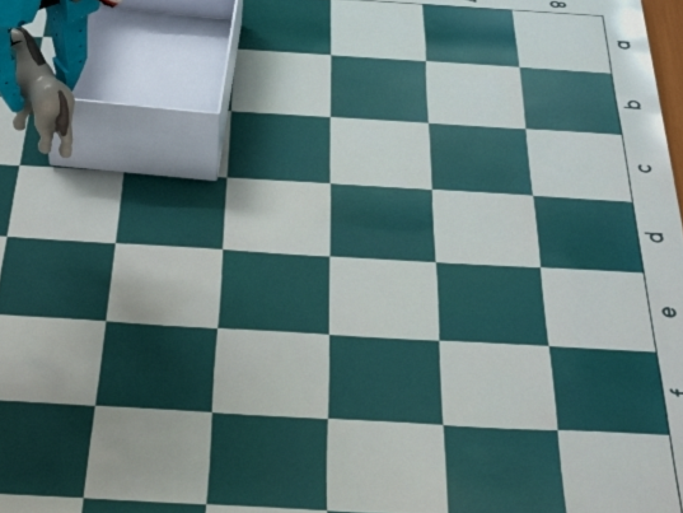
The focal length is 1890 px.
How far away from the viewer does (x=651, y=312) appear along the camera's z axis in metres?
1.00

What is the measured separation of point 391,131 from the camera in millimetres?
1089

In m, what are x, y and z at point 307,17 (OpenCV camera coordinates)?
(-0.021, -0.146, 1.160)

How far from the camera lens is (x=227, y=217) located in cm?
102.7

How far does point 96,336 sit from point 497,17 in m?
0.36

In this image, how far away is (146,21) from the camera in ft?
3.74

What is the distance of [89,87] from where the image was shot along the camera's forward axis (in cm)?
109.2

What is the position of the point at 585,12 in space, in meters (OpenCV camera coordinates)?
(0.153, -0.153, 1.186)

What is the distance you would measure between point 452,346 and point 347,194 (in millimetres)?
124

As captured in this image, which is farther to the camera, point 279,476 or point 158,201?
point 158,201

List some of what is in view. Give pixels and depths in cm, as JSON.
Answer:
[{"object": "grey toy horse", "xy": [40, 75], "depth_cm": 93.6}]

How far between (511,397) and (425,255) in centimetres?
10.7

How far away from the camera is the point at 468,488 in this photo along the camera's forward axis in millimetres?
906

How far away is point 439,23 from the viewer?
1166 millimetres

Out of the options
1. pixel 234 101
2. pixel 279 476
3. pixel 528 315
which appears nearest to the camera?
pixel 279 476

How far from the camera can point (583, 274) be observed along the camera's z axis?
1017 millimetres

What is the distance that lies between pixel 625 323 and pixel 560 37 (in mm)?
243

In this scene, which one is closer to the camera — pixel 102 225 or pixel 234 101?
pixel 102 225
